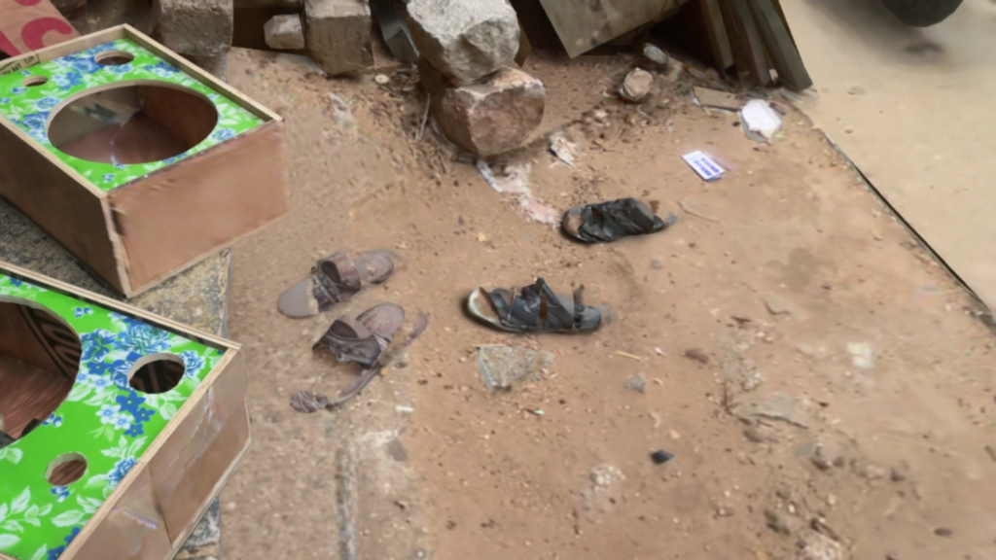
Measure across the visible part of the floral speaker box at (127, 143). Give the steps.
Actual span: about 47.9 cm
Edges: (25, 53), (239, 241)
Apparent span = sqrt((239 - 25)^2 + (241 - 53)^2) = 285 px
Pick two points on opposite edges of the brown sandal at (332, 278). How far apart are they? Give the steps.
Actual span: about 9.1 cm
Edges: (323, 261), (344, 301)
Apparent span = sqrt((344 - 323)^2 + (301 - 261)^2) = 45 px
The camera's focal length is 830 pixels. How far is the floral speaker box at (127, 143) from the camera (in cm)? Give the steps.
Depth = focal length * actual span / apparent span = 830 * 47.9 / 285 = 139.5 cm
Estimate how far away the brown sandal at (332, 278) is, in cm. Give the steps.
Depth = focal length * actual span / apparent span = 830 * 9.1 / 45 = 167.8 cm
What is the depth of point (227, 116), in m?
1.335
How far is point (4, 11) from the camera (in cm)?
155.8
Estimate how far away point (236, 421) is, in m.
1.009
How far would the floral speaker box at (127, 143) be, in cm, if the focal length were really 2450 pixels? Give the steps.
Depth = focal length * actual span / apparent span = 2450 * 47.9 / 285 = 411.8 cm
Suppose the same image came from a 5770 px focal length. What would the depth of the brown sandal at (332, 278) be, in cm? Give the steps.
Depth = focal length * actual span / apparent span = 5770 * 9.1 / 45 = 1166.8 cm
